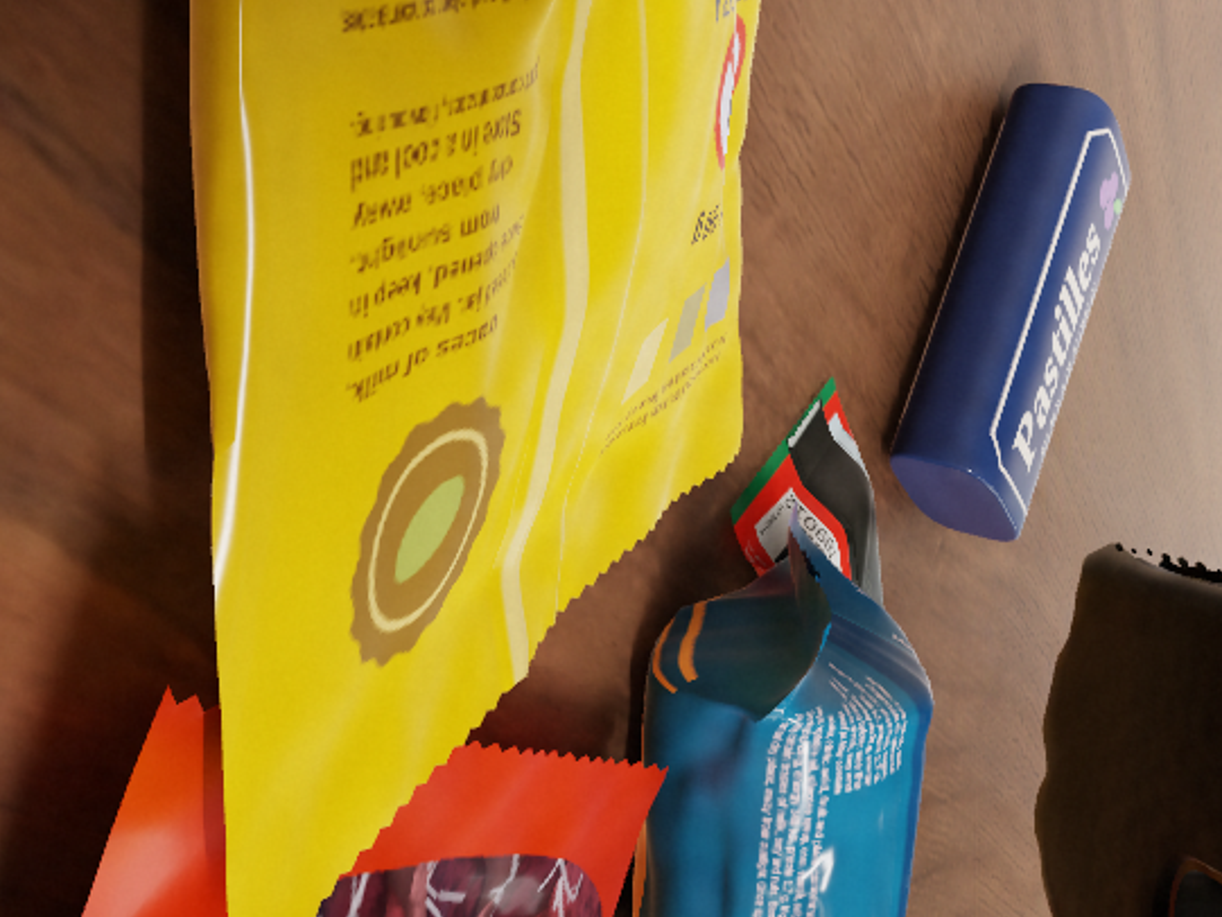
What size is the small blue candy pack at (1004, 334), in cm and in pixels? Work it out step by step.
Actual span: about 8.6 cm
Edge pixels: (944, 526), (1082, 88)
Span in the image = sqrt((1082 - 944)^2 + (526 - 88)^2) = 459 px
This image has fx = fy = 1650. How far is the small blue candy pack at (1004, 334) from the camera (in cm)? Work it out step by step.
Distance from the camera = focal length * actual span / span in the image = 1650 * 8.6 / 459 = 30.9 cm
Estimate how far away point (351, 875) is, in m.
0.157
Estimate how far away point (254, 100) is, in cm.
11.3
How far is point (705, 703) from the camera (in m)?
0.215
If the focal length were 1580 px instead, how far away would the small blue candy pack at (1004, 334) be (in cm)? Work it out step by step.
Distance from the camera = focal length * actual span / span in the image = 1580 * 8.6 / 459 = 29.6 cm
